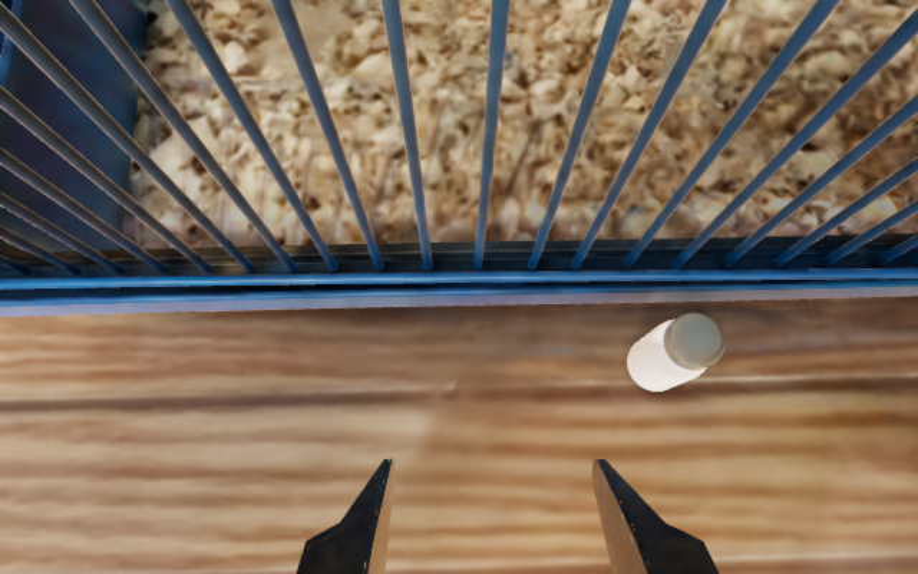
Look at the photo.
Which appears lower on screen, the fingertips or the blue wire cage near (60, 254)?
the fingertips

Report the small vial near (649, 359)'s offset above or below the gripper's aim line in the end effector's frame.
down by 0.7 inches

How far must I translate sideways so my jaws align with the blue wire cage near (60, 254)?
left by 4.9 inches

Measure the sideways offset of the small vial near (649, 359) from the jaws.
right by 2.5 inches

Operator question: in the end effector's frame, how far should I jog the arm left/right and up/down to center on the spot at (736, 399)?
right by 4.2 inches; down by 1.9 inches

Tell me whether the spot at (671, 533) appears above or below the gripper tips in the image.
below

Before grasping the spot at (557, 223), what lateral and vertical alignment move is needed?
right by 1.3 inches; up by 0.8 inches

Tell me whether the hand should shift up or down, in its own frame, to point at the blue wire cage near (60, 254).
up

